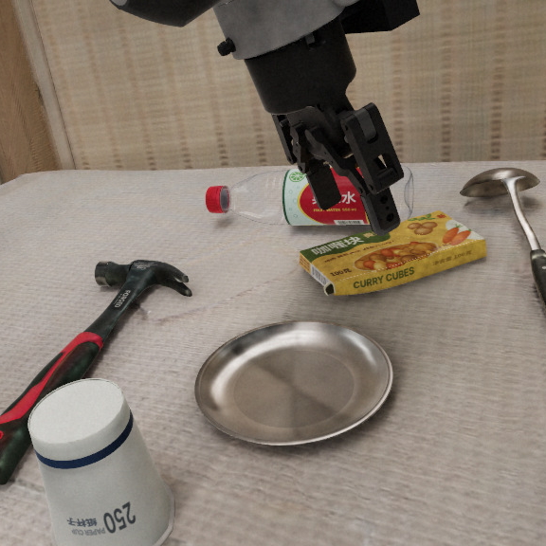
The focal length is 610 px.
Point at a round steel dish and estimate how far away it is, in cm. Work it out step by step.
Location: (318, 370)
Edges: (195, 382), (392, 382)
Apparent span = 392 - 195 = 197 px
True span: about 13.7 cm
Distance from the camera = focal length * true span / apparent span = 610 * 13.7 / 197 = 42.4 cm
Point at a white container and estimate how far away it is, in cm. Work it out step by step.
Location: (102, 432)
Edges: (41, 478), (151, 456)
Apparent span = sqrt((151 - 41)^2 + (478 - 456)^2) = 112 px
True span: about 6.0 cm
Distance from the camera = focal length * true span / apparent span = 610 * 6.0 / 112 = 32.7 cm
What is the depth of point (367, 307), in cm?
51.3
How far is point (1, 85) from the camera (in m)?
1.23
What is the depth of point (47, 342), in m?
0.56
